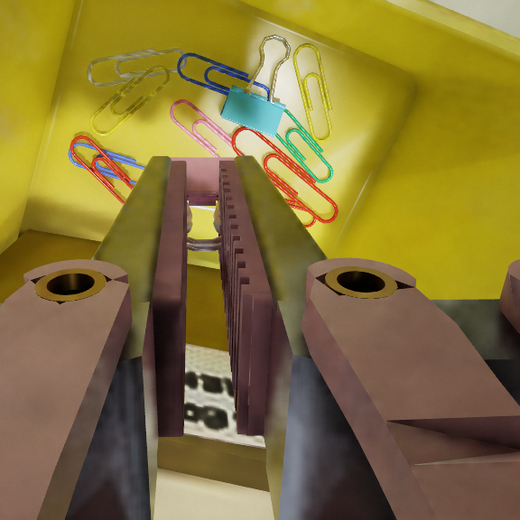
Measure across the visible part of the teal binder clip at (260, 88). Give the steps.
Physical span ≈ 3.1 cm
Edges: (246, 127), (280, 36)
Span in pixels = sqrt((280 - 246)^2 + (127 - 36)^2) = 97 px
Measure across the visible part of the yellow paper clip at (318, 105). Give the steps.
Physical span ≈ 3.3 cm
Edges: (302, 44), (327, 140)
Span in pixels = sqrt((327 - 302)^2 + (140 - 44)^2) = 99 px
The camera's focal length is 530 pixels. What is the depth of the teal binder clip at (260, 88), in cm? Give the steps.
Depth = focal length * physical span / span in pixels = 530 * 3.1 / 97 = 16.9 cm
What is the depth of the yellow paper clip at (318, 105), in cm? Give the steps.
Depth = focal length * physical span / span in pixels = 530 * 3.3 / 99 = 17.7 cm
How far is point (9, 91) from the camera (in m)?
0.139
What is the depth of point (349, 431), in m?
0.046
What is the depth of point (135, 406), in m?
0.046
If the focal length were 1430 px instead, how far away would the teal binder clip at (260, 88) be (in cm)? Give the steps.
Depth = focal length * physical span / span in pixels = 1430 * 3.1 / 97 = 45.7 cm
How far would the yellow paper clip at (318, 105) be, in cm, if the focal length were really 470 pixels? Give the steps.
Depth = focal length * physical span / span in pixels = 470 * 3.3 / 99 = 15.7 cm
